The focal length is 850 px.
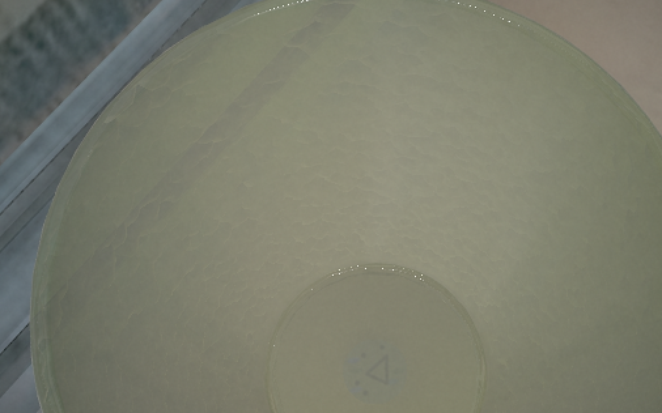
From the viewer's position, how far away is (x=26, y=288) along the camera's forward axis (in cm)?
24.9

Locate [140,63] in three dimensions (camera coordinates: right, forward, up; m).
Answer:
(-0.059, 0.269, 0.044)

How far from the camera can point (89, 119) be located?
265 millimetres

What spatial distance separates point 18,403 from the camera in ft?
0.79

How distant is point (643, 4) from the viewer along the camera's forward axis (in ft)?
0.70

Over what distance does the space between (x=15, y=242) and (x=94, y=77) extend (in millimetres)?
56

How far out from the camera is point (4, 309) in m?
0.25

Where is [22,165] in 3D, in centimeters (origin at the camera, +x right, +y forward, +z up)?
(-9.2, 26.0, 1.2)

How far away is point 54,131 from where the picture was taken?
0.863 ft

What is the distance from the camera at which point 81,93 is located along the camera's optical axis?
26.6cm

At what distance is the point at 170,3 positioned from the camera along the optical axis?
0.898 ft

